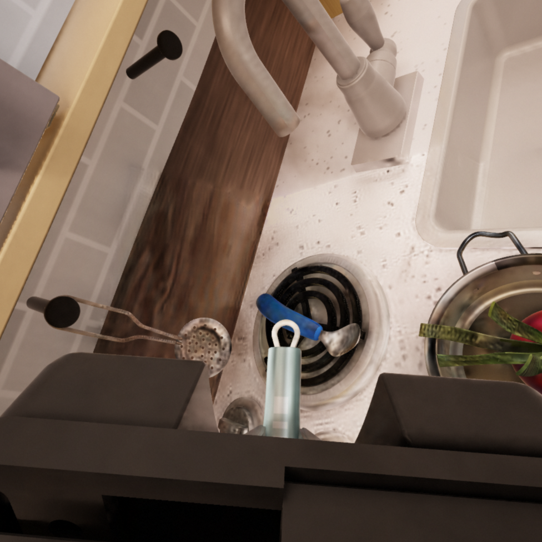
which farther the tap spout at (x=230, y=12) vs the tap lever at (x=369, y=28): the tap lever
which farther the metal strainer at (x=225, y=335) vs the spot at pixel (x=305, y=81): the spot at pixel (x=305, y=81)
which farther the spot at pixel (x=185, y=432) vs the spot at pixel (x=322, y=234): the spot at pixel (x=322, y=234)
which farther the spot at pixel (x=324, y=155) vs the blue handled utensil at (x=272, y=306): the spot at pixel (x=324, y=155)
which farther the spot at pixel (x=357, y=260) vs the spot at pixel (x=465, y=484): the spot at pixel (x=357, y=260)
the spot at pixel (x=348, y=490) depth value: 3 centimetres
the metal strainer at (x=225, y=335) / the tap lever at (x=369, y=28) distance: 28 centimetres
